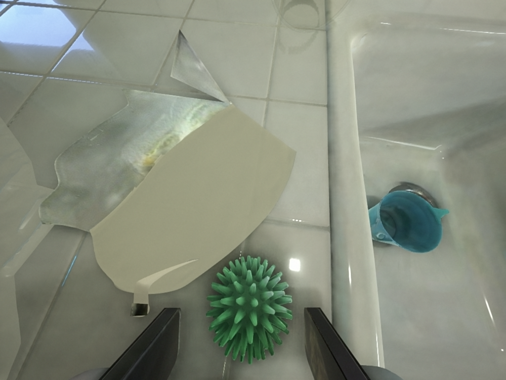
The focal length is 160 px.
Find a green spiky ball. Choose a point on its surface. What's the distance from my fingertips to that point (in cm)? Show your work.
Where the fingertips would meet: at (243, 322), depth ~ 7.9 cm
Green spiky ball: at (251, 294), depth ~ 6.8 cm
Ahead = object depth - fingertip depth = 6.8 - 7.9 = -1.1 cm
Right of the fingertips ~ 0.4 cm
Down from the fingertips ~ -2.1 cm
Distance = sqrt(ahead**2 + right**2 + down**2) = sqrt((-1.1)**2 + 0.4**2 + (-2.1)**2) = 2.4 cm
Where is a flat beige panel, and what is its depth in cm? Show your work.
Position in the image: (166, 210)
Opposite edges: (93, 247), (238, 109)
Apparent size = sqrt((238 - 93)**2 + (247 - 109)**2) = 200 px
Real size ~ 14.8 cm
Depth = focal length * real size / apparent size = 160 * 14.8 / 200 = 11.8 cm
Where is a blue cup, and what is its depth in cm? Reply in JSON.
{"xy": [419, 223], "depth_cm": 26.9}
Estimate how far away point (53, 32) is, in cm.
17.9
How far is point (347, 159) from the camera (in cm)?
12.3
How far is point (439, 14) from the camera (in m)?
0.187
